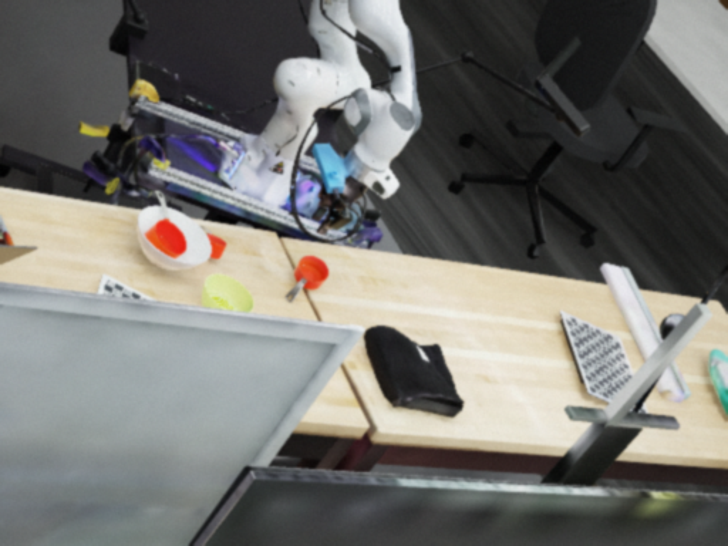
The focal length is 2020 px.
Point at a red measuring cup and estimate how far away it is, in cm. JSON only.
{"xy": [316, 275], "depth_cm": 458.1}
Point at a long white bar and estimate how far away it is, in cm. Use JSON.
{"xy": [632, 317], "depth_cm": 520.6}
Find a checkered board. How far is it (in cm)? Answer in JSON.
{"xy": [605, 374], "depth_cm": 493.0}
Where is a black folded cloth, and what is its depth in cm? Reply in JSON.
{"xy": [403, 370], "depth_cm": 443.0}
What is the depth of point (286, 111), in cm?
461.9
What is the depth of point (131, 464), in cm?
380.0
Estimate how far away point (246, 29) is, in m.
5.405
